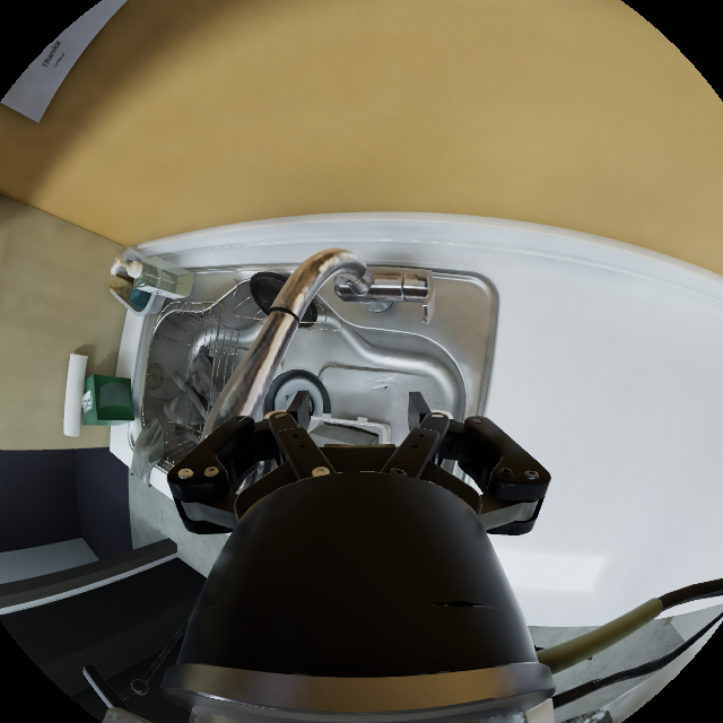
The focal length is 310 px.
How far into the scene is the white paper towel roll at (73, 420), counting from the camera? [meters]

0.537 metres

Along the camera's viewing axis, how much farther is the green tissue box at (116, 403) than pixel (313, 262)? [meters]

0.344 metres

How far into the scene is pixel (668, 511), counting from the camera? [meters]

0.275 metres

